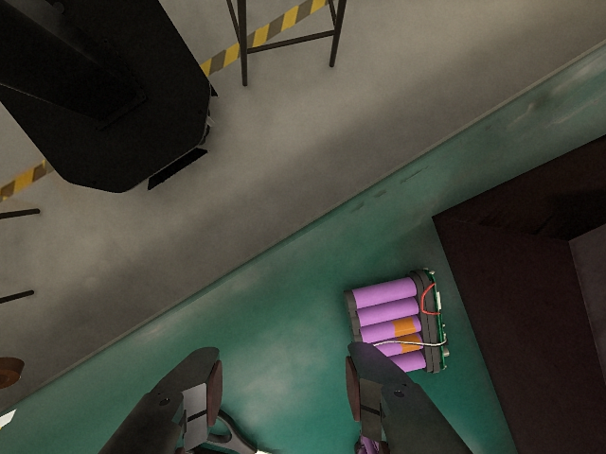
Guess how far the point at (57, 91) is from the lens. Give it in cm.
46.5 centimeters
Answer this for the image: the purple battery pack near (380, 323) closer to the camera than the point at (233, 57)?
yep
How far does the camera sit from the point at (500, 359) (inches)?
9.9 inches
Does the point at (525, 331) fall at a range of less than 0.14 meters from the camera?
nope
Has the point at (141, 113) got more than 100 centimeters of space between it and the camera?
nope
